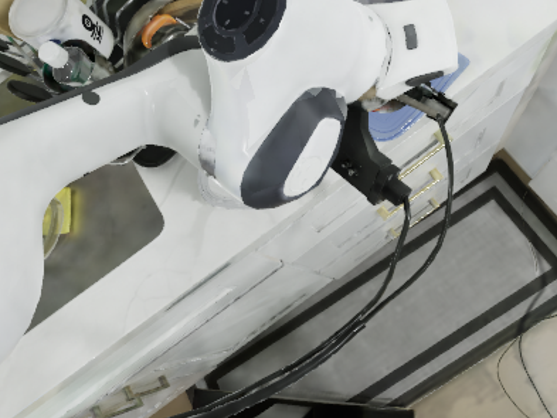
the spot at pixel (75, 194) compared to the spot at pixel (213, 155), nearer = The spot at pixel (213, 155)
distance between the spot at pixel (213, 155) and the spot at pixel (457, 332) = 1.24 m
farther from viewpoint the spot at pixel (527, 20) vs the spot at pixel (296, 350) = The spot at pixel (296, 350)
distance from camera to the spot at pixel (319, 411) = 1.28 m
